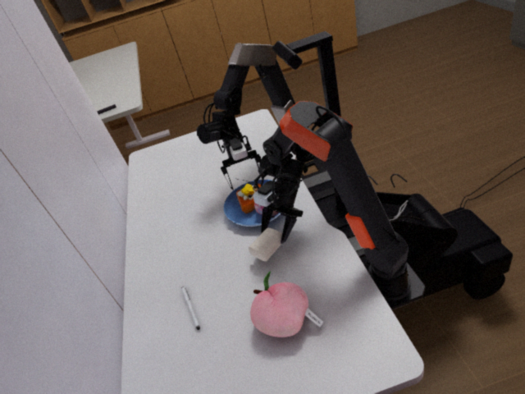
Jaw opening for the white block at [261, 244] in centimetres? No need to be exact. Leave out the unit. -> 6
Estimate the actual length of the white block at [261, 244]. In centimetres, please. No need to be exact. Leave out the unit. -> 9
What's the distance to the pink plush peach at [274, 315] from the camera position in centimetres? No need to be exact. Leave out the unit. -> 82
What is the true 3D distance from the pink plush peach at [274, 315] to the white block at [261, 244] in centimetres? No need to be exact. Leave out the unit. -> 22
